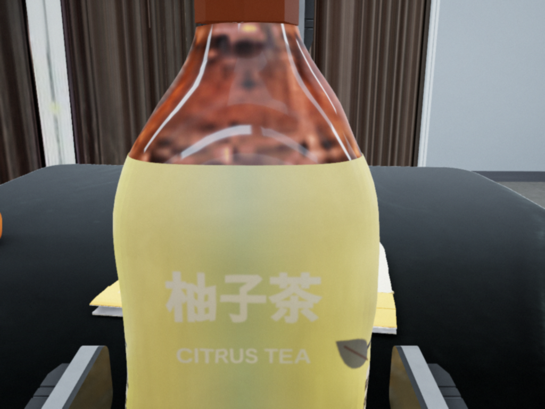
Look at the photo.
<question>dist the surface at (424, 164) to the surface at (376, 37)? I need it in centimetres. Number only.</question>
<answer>38.5</answer>
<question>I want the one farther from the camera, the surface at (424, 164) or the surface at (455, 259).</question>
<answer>surface at (424, 164)</answer>
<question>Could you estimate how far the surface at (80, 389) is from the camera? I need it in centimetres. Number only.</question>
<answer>13.3</answer>
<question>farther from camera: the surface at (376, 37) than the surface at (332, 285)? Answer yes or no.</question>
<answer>Yes.</answer>
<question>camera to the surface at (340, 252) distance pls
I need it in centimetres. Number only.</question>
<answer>10.8</answer>
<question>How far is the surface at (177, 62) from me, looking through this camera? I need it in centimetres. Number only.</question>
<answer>107.5</answer>
